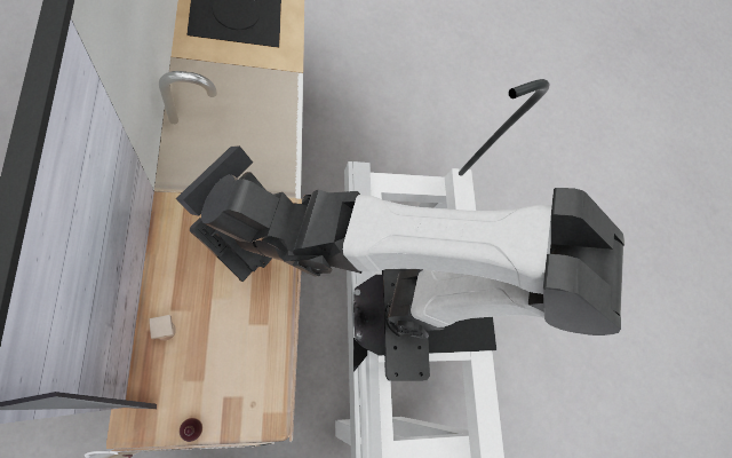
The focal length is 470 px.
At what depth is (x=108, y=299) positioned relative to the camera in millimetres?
567

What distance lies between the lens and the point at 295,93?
35.28 inches

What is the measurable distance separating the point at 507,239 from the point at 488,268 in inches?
1.26

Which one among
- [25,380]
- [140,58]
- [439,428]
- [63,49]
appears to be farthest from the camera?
[439,428]

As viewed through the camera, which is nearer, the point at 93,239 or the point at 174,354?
the point at 93,239

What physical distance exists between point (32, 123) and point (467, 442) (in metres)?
0.739

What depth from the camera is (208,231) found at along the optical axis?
571 mm

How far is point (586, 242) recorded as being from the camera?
0.417 metres

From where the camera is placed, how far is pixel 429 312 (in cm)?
59.1

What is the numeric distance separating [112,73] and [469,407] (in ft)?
2.317

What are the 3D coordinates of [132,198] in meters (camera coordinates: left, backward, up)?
(0.319, -0.646, 0.041)

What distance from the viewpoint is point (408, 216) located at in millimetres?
434

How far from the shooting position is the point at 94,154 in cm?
49.3

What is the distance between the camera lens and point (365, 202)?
0.457 m

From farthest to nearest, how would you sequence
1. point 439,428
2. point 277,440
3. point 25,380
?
point 439,428, point 277,440, point 25,380

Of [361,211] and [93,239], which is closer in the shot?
[361,211]

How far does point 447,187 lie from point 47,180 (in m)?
0.673

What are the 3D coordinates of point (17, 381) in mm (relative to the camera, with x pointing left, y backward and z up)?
(264, -359, -116)

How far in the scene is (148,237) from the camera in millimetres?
751

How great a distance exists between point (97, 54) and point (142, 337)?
407 mm

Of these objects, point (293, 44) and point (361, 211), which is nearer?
point (361, 211)

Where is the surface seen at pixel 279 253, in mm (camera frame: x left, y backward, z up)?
(94, -513, -27)

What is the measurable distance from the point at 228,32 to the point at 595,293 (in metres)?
0.807
